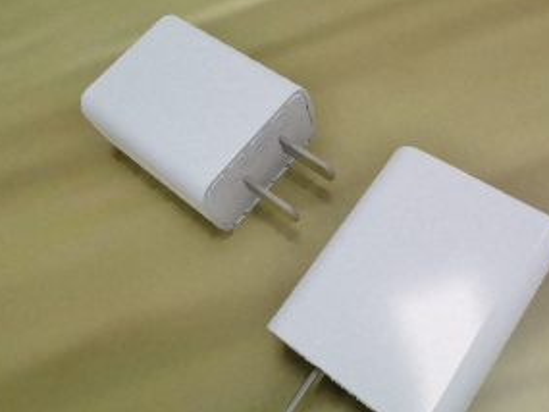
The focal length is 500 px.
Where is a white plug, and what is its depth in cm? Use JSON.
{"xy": [405, 310], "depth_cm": 8.6}
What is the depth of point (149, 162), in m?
0.114
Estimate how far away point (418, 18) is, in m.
0.143
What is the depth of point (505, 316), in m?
0.084
